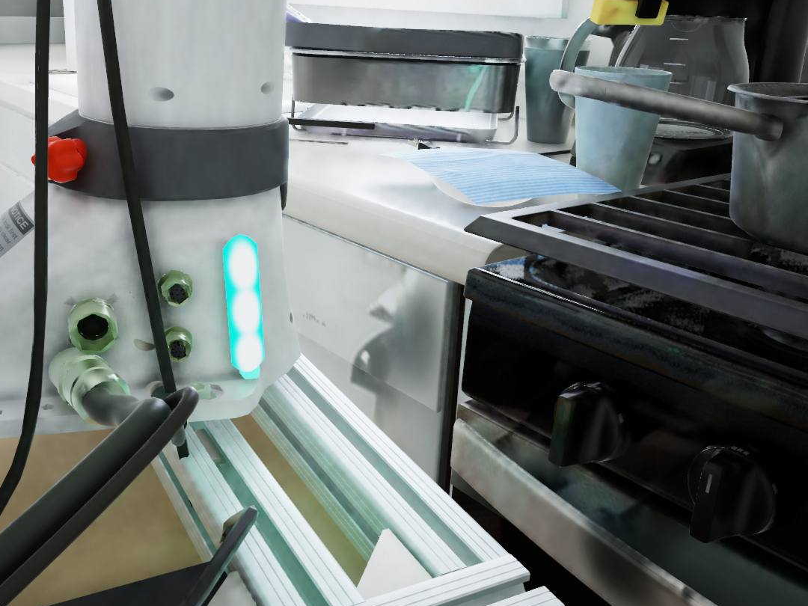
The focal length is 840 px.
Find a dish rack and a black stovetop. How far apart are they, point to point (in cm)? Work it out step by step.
Dish rack: at (323, 81), depth ≈ 113.3 cm
Black stovetop: at (687, 220), depth ≈ 67.2 cm
Difference in the image plane ≈ 35.9 cm
Depth difference = 113.3 - 67.2 = 46.1 cm
Total distance = √(difference in the image plane² + depth difference²) = √(35.9² + 46.1²) = 58.4 cm
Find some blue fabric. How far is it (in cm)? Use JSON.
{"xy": [517, 182], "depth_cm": 74.9}
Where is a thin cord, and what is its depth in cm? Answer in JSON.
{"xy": [154, 445], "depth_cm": 26.9}
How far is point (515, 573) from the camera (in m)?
0.351
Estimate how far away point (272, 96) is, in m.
0.442
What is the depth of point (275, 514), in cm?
38.1
